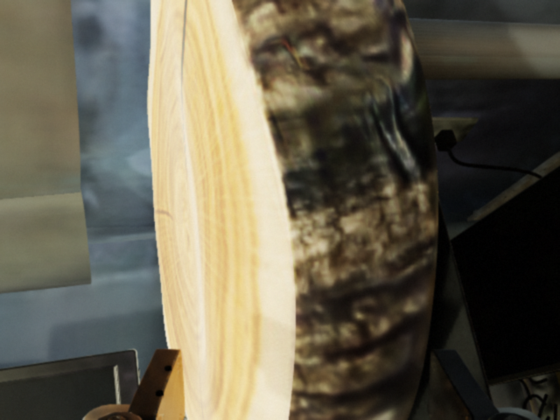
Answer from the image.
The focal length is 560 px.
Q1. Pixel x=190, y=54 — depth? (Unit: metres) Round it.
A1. 0.26 metres

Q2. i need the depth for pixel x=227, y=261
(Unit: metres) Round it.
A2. 0.22 metres

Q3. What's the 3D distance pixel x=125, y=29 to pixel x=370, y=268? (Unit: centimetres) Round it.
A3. 42 centimetres

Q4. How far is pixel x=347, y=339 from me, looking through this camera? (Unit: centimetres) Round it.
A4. 20 centimetres

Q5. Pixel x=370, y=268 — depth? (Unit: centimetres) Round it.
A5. 20 centimetres

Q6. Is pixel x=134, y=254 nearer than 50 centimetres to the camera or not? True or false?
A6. false

